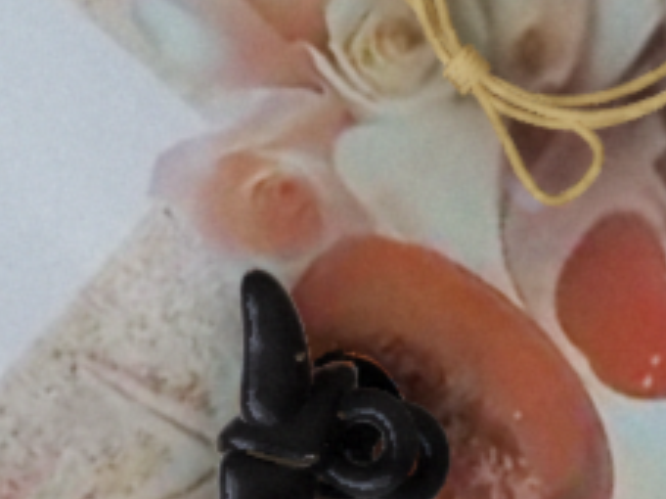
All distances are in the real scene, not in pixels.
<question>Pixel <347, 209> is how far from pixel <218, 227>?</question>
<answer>approx. 1.9 cm</answer>
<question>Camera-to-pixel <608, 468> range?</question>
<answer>approx. 25.7 cm</answer>
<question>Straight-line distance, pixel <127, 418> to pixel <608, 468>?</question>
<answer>approx. 6.9 cm</answer>
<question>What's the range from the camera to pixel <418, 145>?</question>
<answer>approx. 26.0 cm</answer>
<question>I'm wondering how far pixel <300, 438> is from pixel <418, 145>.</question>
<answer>approx. 4.9 cm</answer>
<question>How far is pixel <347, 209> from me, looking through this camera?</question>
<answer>approx. 25.7 cm</answer>
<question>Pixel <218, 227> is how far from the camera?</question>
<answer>approx. 25.6 cm</answer>
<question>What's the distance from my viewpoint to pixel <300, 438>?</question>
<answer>approx. 23.8 cm</answer>
